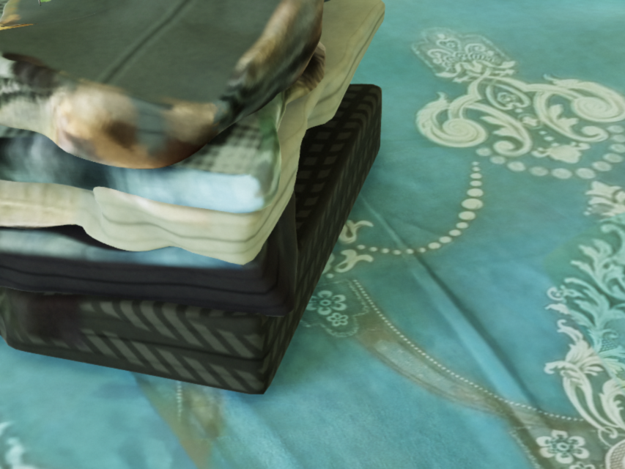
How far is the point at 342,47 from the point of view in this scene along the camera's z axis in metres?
0.913

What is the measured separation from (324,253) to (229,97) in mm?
208

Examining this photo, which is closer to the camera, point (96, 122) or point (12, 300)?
point (96, 122)

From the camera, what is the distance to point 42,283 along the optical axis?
84.0cm

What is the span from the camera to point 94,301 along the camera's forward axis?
82.7 cm

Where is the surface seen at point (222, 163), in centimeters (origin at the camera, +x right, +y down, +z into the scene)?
(-5.5, -4.4, 76.2)

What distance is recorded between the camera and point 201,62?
2.585ft

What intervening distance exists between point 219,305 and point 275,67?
0.524 ft

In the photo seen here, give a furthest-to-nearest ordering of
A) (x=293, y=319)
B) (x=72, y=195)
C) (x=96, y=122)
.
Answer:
1. (x=293, y=319)
2. (x=72, y=195)
3. (x=96, y=122)

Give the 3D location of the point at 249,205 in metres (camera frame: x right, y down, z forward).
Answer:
(-0.038, -0.017, 0.746)

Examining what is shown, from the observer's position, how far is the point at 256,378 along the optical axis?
81.9cm

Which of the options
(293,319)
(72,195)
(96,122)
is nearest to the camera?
(96,122)

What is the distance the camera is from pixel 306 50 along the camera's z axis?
2.783ft

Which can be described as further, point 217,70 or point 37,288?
point 37,288

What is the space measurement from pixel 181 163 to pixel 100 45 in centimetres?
10.7

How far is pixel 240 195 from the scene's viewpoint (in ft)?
2.441

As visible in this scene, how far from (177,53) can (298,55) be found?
0.088 meters

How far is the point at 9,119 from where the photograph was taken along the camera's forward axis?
0.775 m

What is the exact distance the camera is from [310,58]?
854mm

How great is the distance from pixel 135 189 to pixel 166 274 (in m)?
0.063

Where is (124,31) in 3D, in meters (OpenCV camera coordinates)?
(-0.125, -0.135, 0.825)

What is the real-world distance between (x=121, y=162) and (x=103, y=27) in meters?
0.126

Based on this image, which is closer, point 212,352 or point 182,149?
point 182,149
